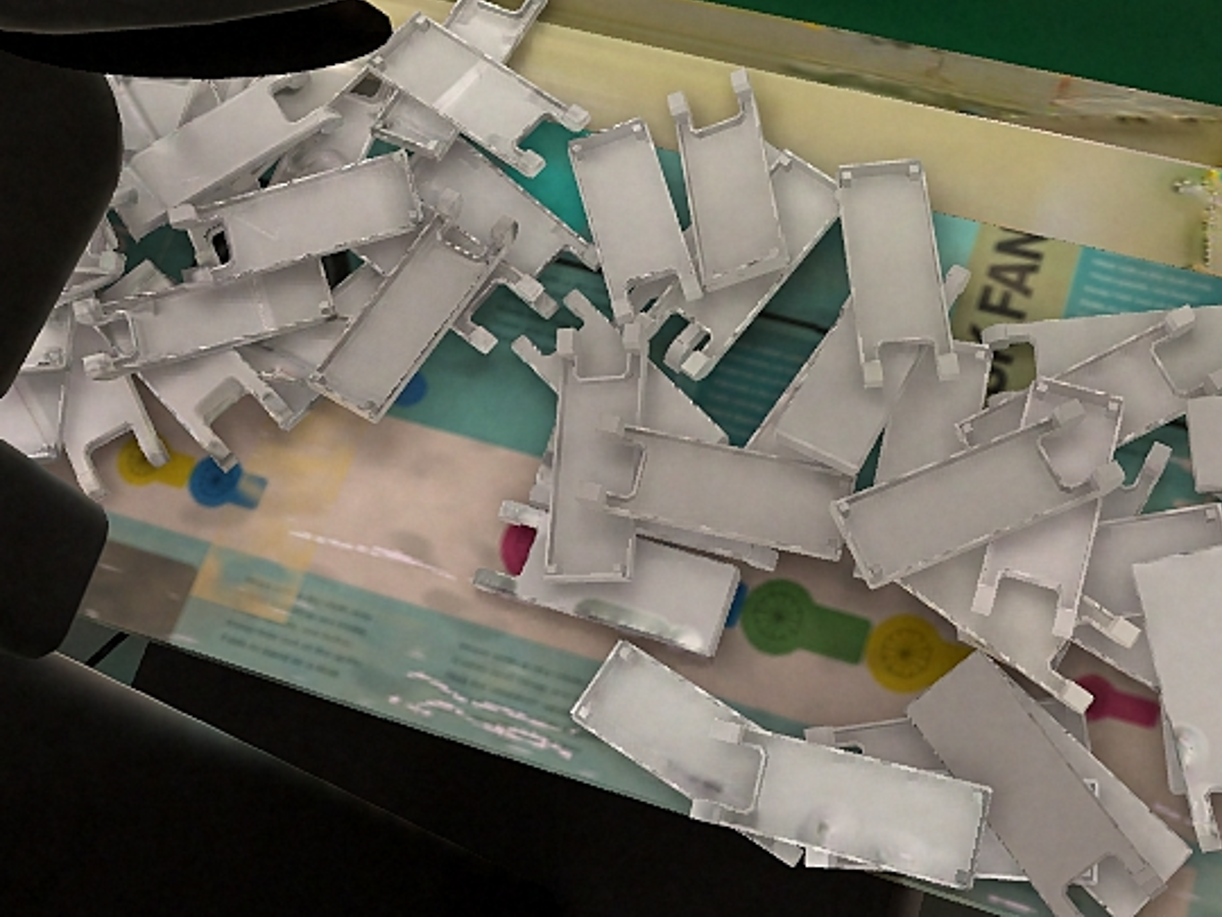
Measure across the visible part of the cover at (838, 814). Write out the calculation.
True span ≈ 3.7 cm
Endpoints: (829, 853), (854, 754)
Apparent span = √((854 − 829)² + (853 − 754)²) = 102 px
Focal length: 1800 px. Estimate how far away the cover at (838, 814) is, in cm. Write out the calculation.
Depth = focal length × true span ÷ apparent span = 1800 × 3.7 ÷ 102 = 65.3 cm
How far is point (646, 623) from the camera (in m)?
0.721
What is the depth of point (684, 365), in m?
0.749
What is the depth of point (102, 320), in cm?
78.4
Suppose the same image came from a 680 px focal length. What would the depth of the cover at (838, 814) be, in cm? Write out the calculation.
Depth = focal length × true span ÷ apparent span = 680 × 3.7 ÷ 102 = 24.7 cm
